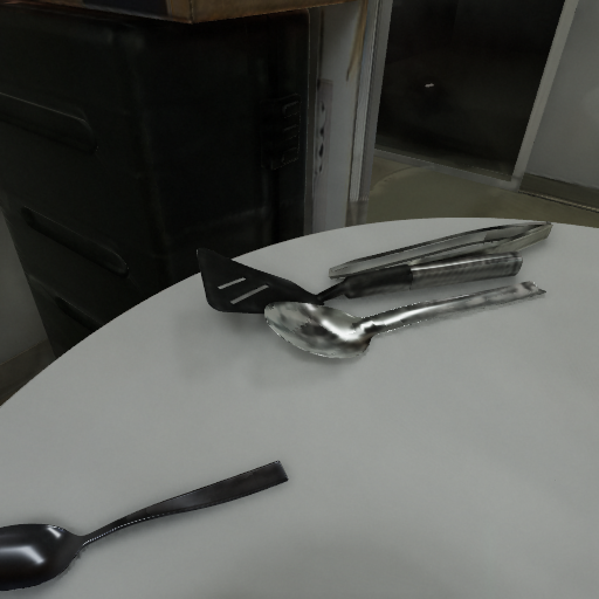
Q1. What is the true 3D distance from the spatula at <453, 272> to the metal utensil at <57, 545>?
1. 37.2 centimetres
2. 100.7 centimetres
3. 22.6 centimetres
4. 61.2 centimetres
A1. 1

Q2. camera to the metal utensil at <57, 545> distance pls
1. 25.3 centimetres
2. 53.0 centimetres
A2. 1

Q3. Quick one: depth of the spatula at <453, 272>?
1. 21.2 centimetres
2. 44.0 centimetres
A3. 2

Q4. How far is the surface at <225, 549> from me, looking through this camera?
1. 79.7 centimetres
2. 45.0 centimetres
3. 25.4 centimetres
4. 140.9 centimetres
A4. 3

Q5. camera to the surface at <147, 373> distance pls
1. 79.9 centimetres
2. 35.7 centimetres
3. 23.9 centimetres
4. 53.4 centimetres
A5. 2

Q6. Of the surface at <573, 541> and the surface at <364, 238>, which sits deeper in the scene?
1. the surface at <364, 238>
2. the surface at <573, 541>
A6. 1

